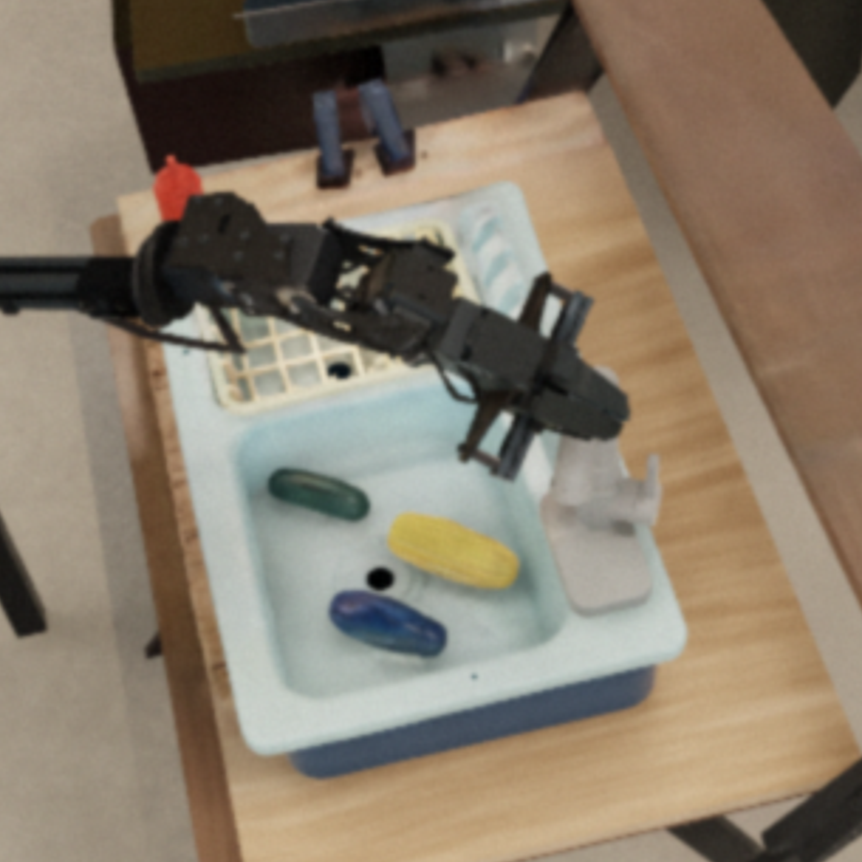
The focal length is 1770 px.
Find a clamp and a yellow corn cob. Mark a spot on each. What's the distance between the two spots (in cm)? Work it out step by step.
Clamp: pixel (394, 159), depth ≈ 137.5 cm
Yellow corn cob: pixel (462, 546), depth ≈ 110.3 cm
Difference in the image plane ≈ 29.9 cm
Depth difference = 137.5 − 110.3 = 27.2 cm
Total distance = √(difference in the image plane² + depth difference²) = √(29.9² + 27.2²) = 40.4 cm
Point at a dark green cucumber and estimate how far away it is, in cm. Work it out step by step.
Location: (303, 496)
Edges: (269, 479), (369, 507)
Apparent size = √((369 − 269)² + (507 − 479)²) = 104 px
Actual size ≈ 7.0 cm
Depth = focal length × actual size / apparent size = 1770 × 7.0 / 104 = 119.1 cm
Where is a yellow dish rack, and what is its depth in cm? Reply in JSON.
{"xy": [233, 399], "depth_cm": 115.6}
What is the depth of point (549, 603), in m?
1.085
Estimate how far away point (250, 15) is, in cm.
158.2
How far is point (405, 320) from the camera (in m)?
0.820
